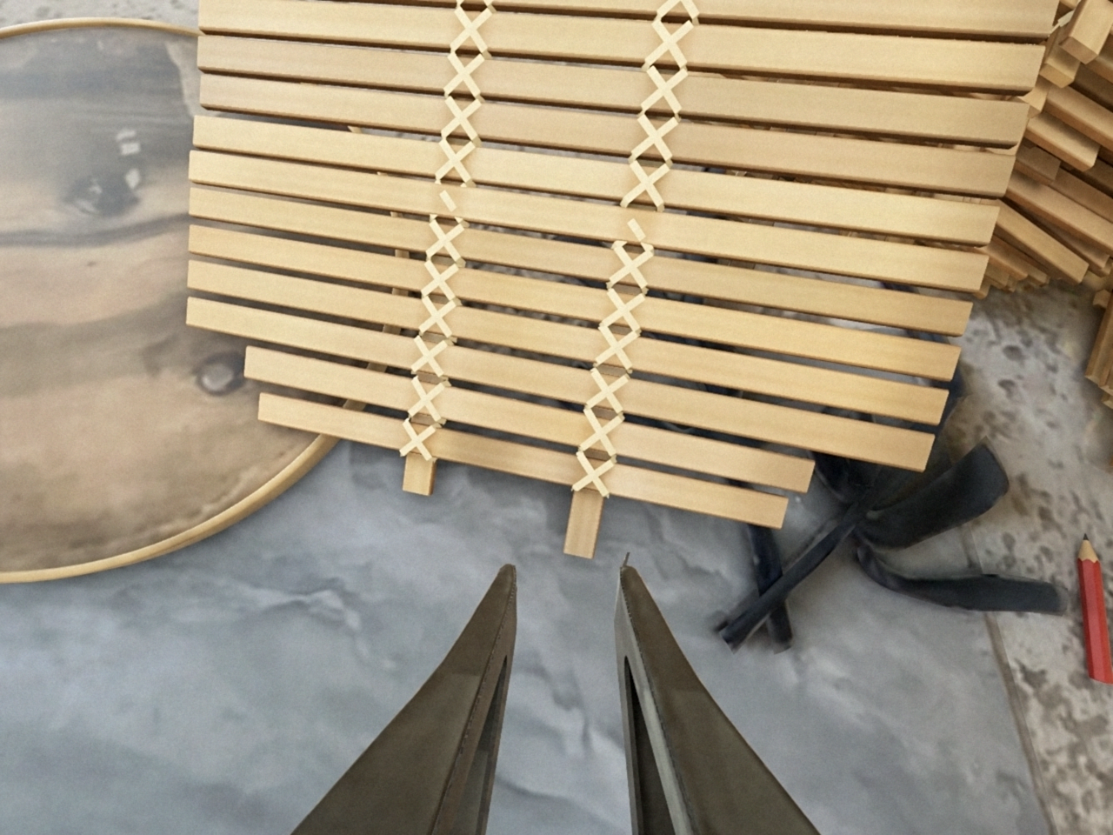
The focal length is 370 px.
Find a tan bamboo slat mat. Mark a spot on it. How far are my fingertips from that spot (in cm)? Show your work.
Where the fingertips would meet: pixel (567, 581), depth ≈ 9.9 cm
Tan bamboo slat mat: pixel (624, 275), depth ≈ 14.9 cm
Ahead = object depth - fingertip depth = 14.9 - 9.9 = 5.0 cm
Right of the fingertips ≈ 2.5 cm
Down from the fingertips ≈ -10.1 cm
Total distance = √(ahead² + right² + down²) = √(5.0² + 2.5² + (-10.1)²) = 11.5 cm
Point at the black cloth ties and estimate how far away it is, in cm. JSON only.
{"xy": [939, 513], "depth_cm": 20.6}
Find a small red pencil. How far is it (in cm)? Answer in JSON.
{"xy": [1099, 635], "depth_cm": 20.8}
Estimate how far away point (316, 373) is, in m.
0.170
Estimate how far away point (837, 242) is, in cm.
13.9
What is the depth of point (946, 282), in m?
0.136
